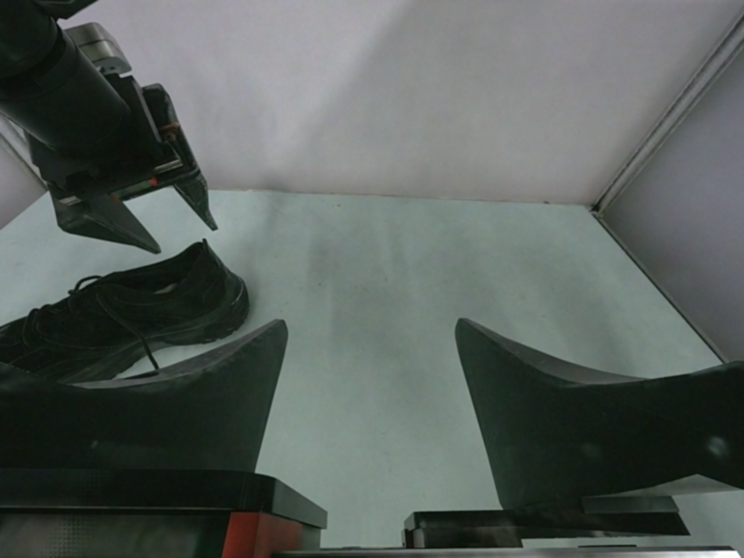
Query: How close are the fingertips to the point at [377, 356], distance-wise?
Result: 24.9 cm
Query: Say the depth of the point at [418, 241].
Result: 53.5 cm
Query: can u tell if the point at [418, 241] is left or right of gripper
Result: right
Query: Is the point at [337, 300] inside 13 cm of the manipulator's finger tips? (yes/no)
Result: no
